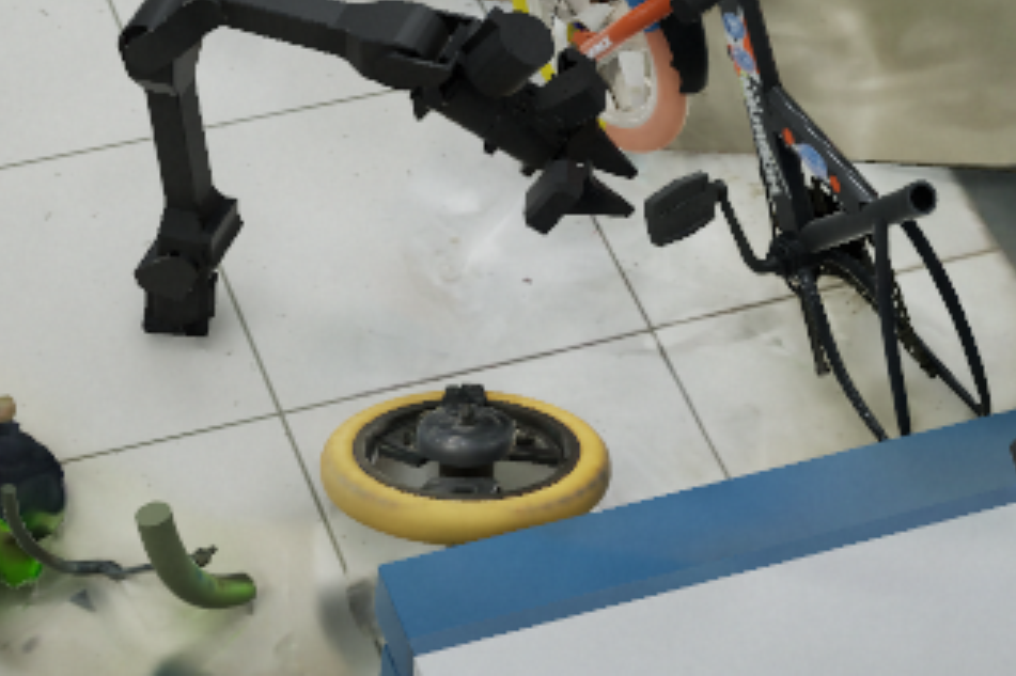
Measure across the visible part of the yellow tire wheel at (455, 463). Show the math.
True span ≈ 26.9 cm
Opposite edges: (327, 495), (595, 430)
Apparent span = √((595 - 327)² + (495 - 430)²) = 276 px
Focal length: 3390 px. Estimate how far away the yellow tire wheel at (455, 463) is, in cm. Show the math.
Depth = focal length × true span / apparent span = 3390 × 26.9 / 276 = 330.4 cm
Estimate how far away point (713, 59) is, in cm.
371.1
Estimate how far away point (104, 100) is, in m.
3.568
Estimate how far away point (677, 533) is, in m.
3.047
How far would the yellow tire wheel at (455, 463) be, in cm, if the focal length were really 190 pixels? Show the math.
Depth = focal length × true span / apparent span = 190 × 26.9 / 276 = 18.5 cm
